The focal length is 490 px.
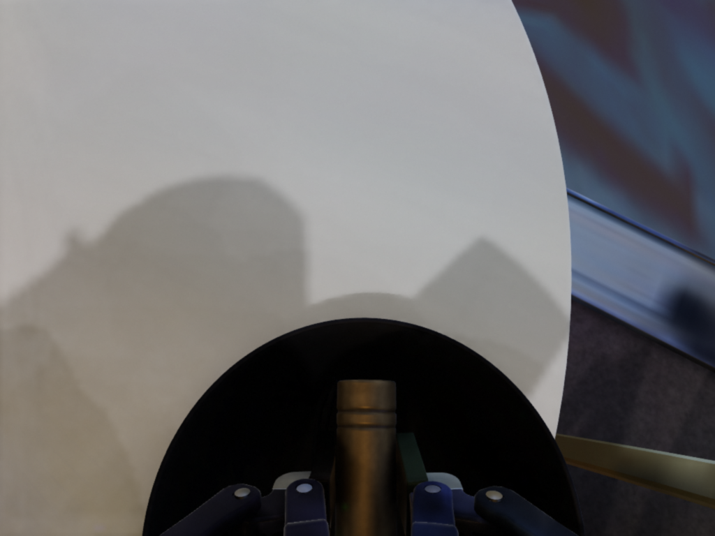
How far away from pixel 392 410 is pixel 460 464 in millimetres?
82

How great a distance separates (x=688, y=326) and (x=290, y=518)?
45.41 inches

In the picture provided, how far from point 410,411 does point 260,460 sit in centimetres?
8.1

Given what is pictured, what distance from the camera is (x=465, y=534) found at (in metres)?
0.147

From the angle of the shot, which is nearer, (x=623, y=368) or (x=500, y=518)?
(x=500, y=518)

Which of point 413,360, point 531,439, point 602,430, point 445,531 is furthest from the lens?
point 602,430

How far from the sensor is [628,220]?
43.70 inches

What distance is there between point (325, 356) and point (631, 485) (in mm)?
978

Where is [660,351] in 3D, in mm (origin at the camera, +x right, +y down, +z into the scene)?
(641, 177, 1041)

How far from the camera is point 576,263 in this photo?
107.5 centimetres

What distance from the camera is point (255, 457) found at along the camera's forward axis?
24.8 centimetres

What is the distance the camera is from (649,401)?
3.306 feet

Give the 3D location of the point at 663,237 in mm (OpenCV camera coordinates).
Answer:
(685, -68, 1100)

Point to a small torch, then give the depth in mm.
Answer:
(364,446), 185 mm

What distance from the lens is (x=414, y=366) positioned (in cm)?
24.6

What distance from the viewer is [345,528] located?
180 mm

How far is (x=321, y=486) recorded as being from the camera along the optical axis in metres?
0.154

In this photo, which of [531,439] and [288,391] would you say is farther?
[288,391]
